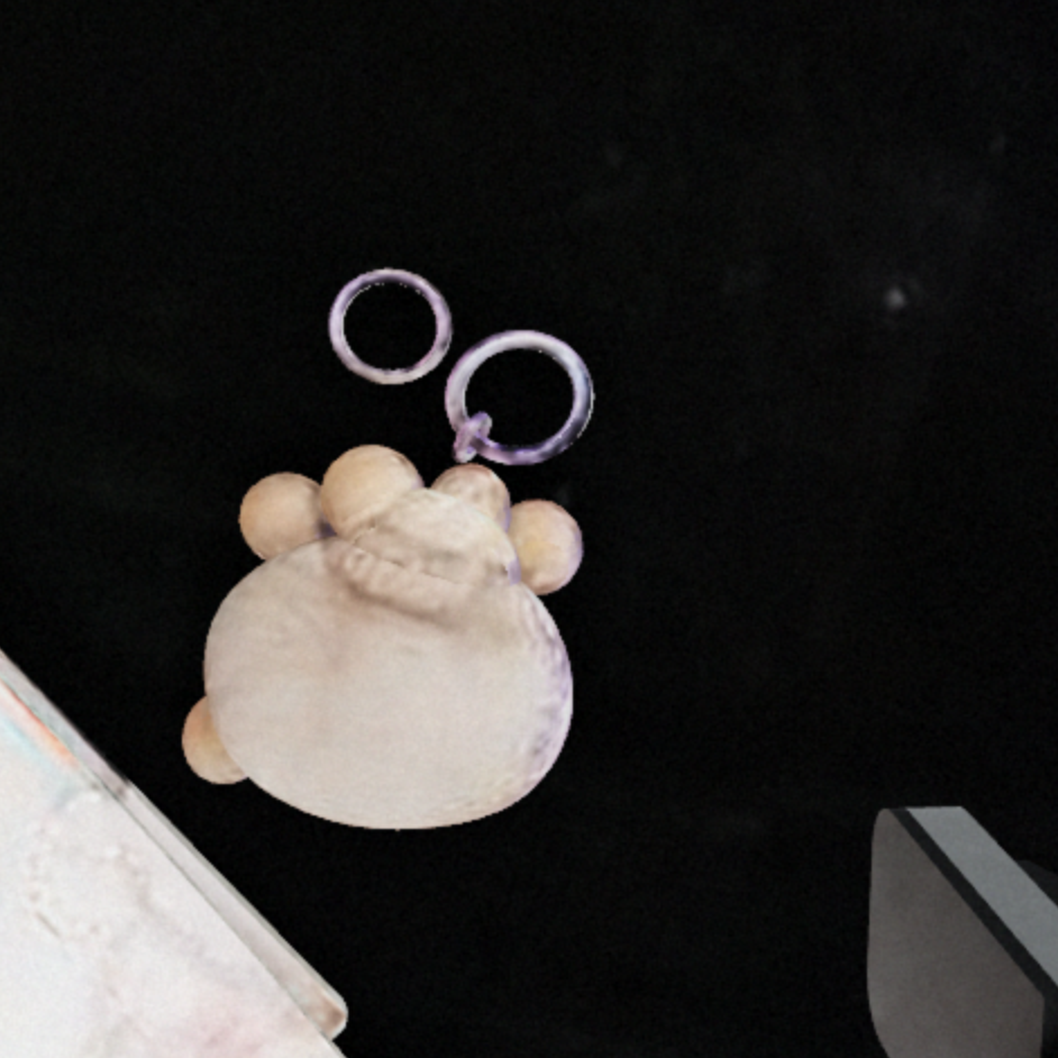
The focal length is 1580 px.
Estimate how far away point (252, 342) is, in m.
0.309
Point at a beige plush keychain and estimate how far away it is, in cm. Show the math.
Position in the image: (317, 650)
Opposite edges: (351, 823), (474, 344)
Size in pixels = √((474 - 351)² + (823 - 344)²) = 495 px
Physical size ≈ 9.2 cm
Distance from the camera = focal length × physical size / size in pixels = 1580 × 9.2 / 495 = 29.4 cm
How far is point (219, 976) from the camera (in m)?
0.322
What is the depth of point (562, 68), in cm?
30.1
